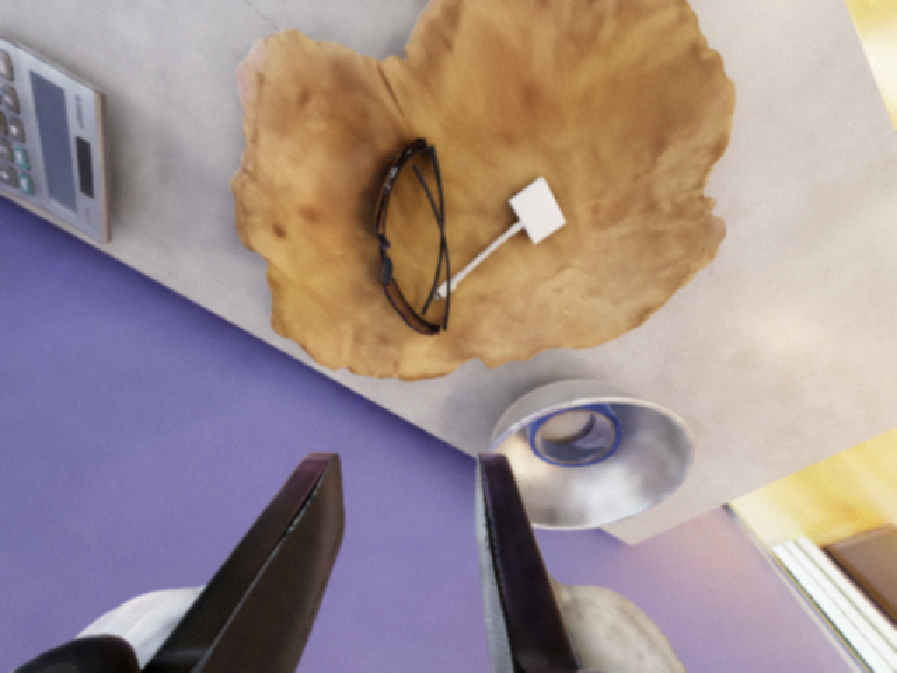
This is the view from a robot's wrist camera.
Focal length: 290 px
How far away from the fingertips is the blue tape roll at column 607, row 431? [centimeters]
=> About 31.1 centimeters
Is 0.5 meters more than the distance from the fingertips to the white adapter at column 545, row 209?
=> Yes
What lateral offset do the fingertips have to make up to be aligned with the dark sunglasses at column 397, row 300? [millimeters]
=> Left 31 millimeters
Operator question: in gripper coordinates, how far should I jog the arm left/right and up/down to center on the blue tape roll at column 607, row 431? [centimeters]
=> Right 17.9 centimeters and down 11.0 centimeters
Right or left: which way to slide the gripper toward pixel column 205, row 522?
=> Left
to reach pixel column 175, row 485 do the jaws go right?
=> No
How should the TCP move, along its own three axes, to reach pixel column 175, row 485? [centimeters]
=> Left 17.4 centimeters, down 8.7 centimeters and forward 11.5 centimeters
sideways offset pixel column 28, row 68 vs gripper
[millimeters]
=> Left 242 millimeters
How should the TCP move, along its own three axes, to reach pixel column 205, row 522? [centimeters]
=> Left 15.1 centimeters, down 10.9 centimeters and forward 10.8 centimeters
